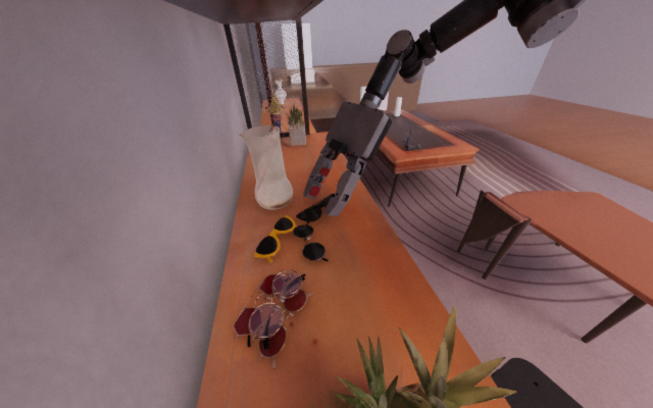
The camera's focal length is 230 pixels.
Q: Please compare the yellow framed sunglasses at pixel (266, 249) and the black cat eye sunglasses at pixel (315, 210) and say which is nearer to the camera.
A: The yellow framed sunglasses
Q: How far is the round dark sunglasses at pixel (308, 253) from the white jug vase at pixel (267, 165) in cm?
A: Approximately 23.7cm
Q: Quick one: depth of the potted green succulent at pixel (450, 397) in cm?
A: Approximately 20.2cm
